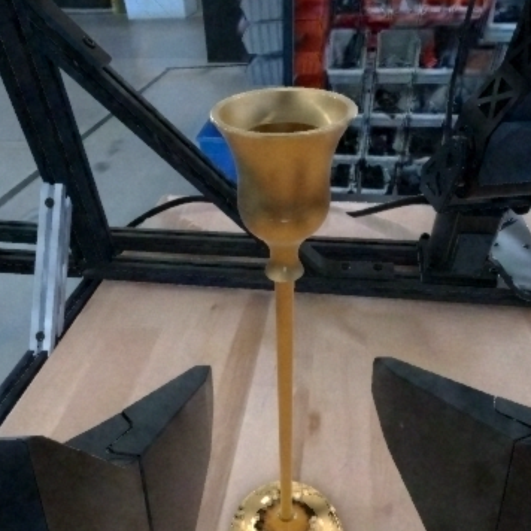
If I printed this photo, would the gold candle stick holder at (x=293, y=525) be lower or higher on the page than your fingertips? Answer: lower
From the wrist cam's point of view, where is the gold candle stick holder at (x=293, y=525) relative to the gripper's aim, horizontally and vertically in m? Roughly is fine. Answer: right: 0.01 m; down: 0.13 m
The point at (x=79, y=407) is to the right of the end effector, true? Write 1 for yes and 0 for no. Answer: 0
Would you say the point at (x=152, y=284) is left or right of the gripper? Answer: left
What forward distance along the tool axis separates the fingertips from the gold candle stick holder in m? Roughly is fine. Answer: 0.09 m
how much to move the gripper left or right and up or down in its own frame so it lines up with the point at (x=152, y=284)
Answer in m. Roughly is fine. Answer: left: 0.11 m; down: 0.06 m
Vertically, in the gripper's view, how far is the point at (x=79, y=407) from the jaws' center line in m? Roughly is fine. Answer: down: 0.12 m
